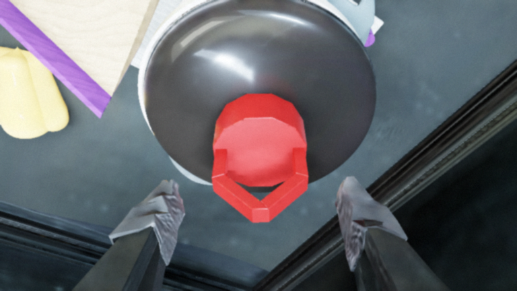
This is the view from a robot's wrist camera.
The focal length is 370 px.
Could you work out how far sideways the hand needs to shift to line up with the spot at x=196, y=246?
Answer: 6.3 centimeters left
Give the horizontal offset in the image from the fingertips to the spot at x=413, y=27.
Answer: 9.2 centimeters right
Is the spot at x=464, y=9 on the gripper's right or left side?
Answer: right
